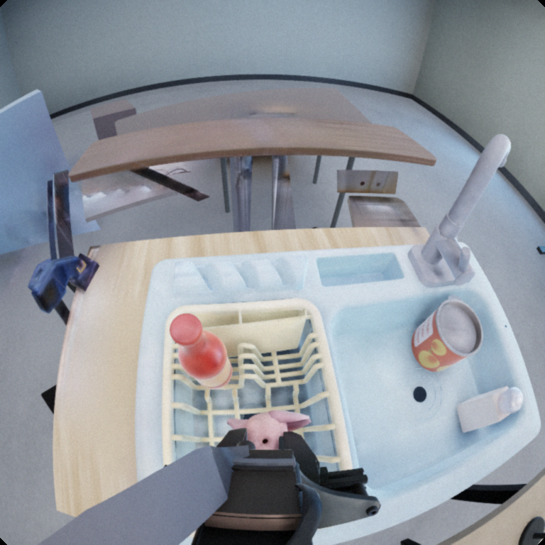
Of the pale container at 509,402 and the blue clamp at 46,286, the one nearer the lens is the pale container.
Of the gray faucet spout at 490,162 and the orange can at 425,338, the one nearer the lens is the gray faucet spout.
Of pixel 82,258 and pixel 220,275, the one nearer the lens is pixel 220,275.
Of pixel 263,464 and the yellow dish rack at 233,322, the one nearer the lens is pixel 263,464.
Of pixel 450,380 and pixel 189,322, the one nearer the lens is pixel 189,322.
